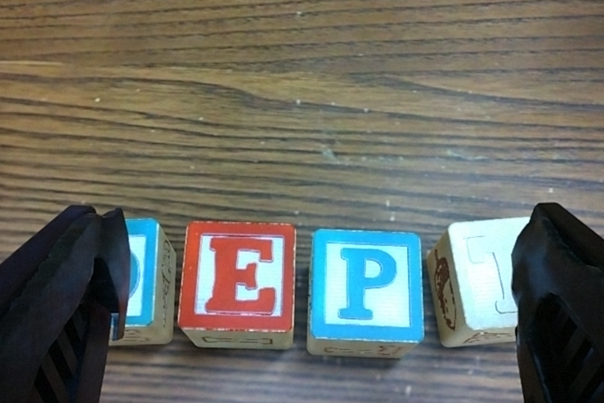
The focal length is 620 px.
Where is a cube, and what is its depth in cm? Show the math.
Position in the image: (371, 288)
Endpoints: (309, 292), (422, 295)
Apparent size = sqrt((422 - 309)^2 + (295 - 292)^2) = 113 px
Physical size ≈ 3.0 cm
Depth = focal length * physical size / apparent size = 620 * 3.0 / 113 = 16.5 cm
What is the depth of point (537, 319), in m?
0.090
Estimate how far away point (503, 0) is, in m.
0.237
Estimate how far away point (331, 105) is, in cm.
21.9
